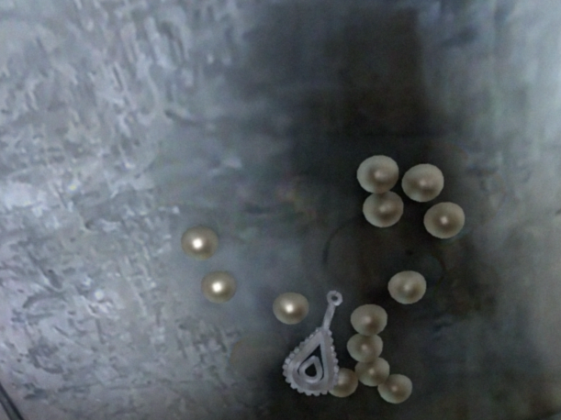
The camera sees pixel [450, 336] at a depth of 145 millimeters.
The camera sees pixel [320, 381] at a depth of 146 millimeters.
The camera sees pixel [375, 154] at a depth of 123 millimeters.
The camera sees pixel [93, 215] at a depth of 127 millimeters.
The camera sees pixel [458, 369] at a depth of 150 millimeters.
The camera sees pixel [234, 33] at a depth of 110 millimeters.
